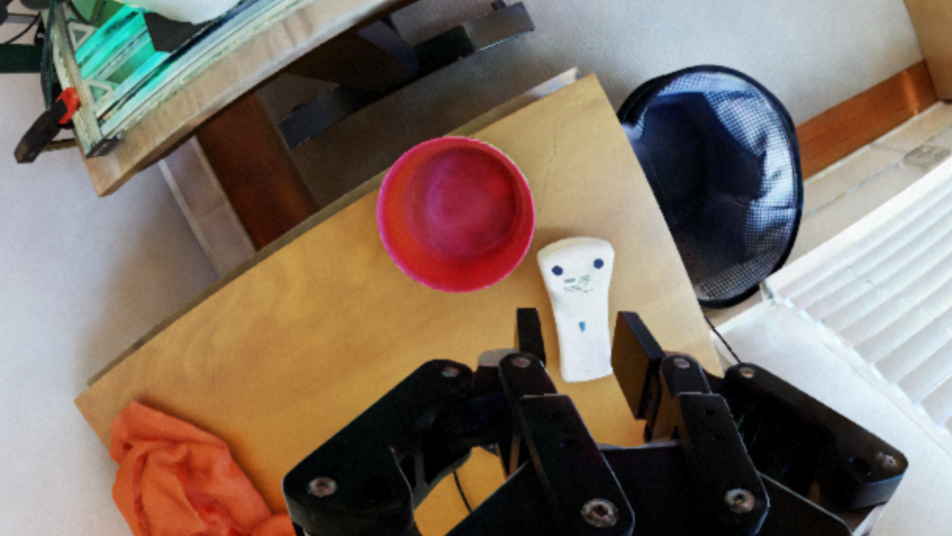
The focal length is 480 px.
Projected onto the approach axis, the distance from the fingertips to the point at column 618, row 244 comes to 0.25 meters.
Compared with the fingertips, the point at column 257, row 322 sits off to the side by 0.27 meters left.
The off-center distance of the white fan remote control at column 585, row 274 from the gripper centerline is 0.05 meters right.
Measured against the claw, the point at column 379, row 352 lies left.
